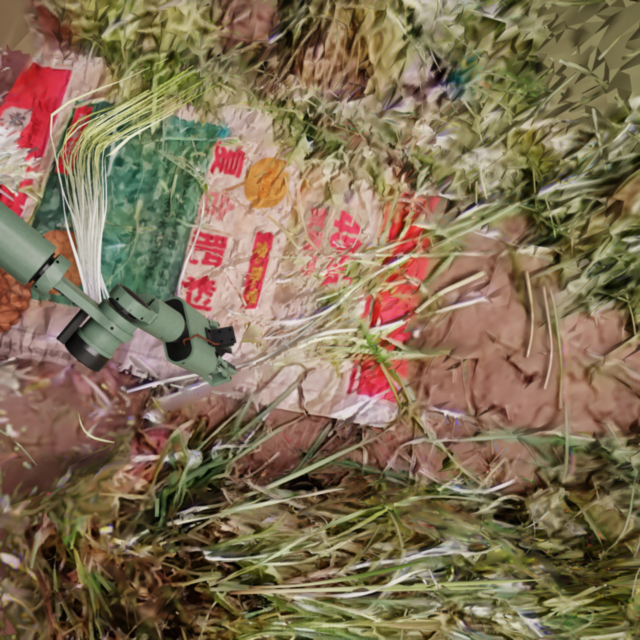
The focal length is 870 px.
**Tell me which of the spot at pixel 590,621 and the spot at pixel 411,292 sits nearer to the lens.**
The spot at pixel 590,621 is nearer the lens.

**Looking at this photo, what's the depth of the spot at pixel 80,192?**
5.0 ft, roughly.

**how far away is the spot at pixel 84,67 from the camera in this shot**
5.5 ft.

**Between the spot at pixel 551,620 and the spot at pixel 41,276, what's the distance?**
They're about 2.6 ft apart.

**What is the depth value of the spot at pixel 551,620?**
3.9 ft from the camera.

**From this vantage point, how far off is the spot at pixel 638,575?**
Approximately 4.3 ft.

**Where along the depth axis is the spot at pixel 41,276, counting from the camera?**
Its depth is about 3.4 ft.

